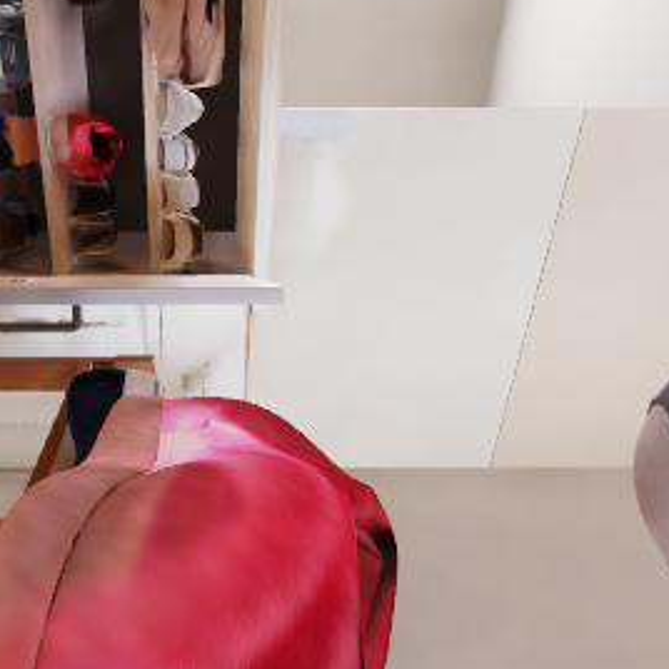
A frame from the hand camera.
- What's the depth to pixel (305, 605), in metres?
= 0.092
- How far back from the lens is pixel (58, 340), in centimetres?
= 79.9
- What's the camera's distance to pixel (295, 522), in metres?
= 0.106
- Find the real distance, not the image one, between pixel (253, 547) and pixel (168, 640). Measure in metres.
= 0.022
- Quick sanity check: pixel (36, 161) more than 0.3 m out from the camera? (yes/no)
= Yes
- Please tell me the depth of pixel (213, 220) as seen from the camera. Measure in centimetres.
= 114.5
